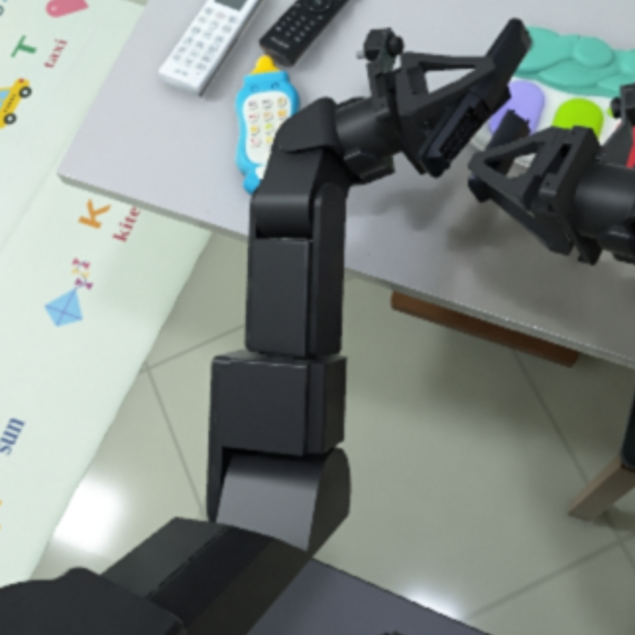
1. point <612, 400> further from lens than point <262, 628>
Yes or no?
Yes.
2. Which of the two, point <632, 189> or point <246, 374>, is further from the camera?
Point <246, 374>.
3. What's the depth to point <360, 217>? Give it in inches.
Approximately 39.3 in.
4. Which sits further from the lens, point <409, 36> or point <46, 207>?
Point <46, 207>.
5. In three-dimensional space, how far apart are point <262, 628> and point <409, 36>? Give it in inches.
Approximately 32.4 in.
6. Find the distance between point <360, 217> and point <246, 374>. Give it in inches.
Approximately 9.2 in.
